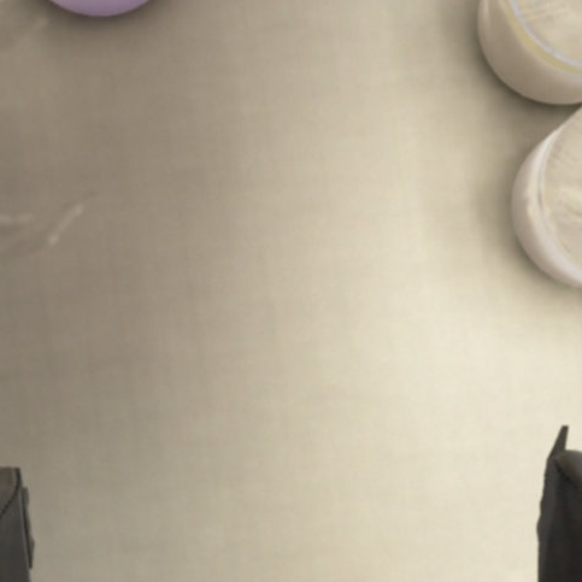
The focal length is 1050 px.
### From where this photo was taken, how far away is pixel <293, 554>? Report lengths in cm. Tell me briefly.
Pixel <293, 554> appears at a camera distance of 40.2 cm.

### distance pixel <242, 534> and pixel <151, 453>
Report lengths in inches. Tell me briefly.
Measured in 3D, the distance from pixel <242, 534> to pixel <151, 453> is 1.8 in.

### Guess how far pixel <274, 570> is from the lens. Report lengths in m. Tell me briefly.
From where the picture was taken, pixel <274, 570> is about 0.401 m away.

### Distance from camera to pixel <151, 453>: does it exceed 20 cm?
yep

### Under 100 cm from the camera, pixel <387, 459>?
yep

